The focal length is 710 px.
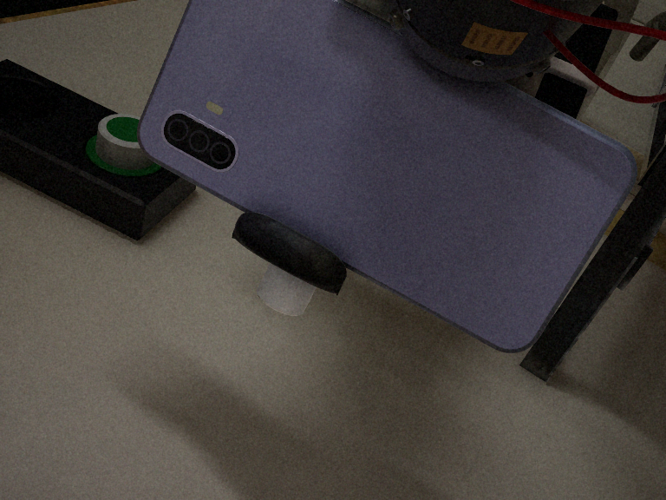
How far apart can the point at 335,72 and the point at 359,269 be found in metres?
0.06

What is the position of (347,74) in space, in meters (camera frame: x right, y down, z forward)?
(0.004, -0.055, 0.220)

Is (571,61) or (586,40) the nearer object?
(571,61)

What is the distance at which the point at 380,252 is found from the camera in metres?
0.23

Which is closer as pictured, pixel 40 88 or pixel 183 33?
pixel 183 33

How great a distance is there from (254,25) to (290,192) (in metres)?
0.05

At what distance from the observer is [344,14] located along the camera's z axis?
21.7 centimetres

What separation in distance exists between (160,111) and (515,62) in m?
0.11

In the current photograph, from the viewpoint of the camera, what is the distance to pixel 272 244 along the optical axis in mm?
223

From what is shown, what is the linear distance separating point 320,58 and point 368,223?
54mm

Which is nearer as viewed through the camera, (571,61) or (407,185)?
(571,61)

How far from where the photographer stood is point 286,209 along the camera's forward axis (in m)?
0.23

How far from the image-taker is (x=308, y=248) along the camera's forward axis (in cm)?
22.3

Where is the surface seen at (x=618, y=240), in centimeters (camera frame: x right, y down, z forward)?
(13.7, -0.5, 34.0)

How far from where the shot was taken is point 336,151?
0.23 meters

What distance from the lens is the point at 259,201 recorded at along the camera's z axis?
9.16 inches

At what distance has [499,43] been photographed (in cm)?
17.6
